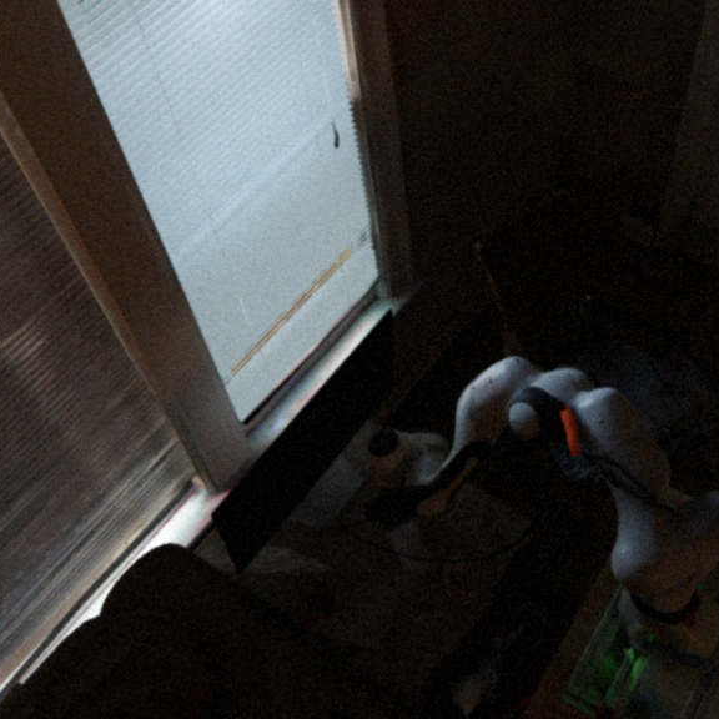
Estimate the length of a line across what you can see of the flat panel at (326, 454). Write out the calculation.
Real size ≈ 60.9 cm
Opposite edges: (232, 562), (394, 376)
Size in the image = sqrt((394 - 232)^2 + (562 - 376)^2) = 247 px
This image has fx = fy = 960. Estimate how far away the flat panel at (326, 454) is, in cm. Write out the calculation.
Depth = focal length * real size / size in the image = 960 * 60.9 / 247 = 236.7 cm
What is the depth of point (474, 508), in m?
2.36
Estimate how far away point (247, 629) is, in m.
2.08
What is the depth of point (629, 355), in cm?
271.6
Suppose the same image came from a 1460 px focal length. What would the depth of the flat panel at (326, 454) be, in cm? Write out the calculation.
Depth = focal length * real size / size in the image = 1460 * 60.9 / 247 = 360.0 cm
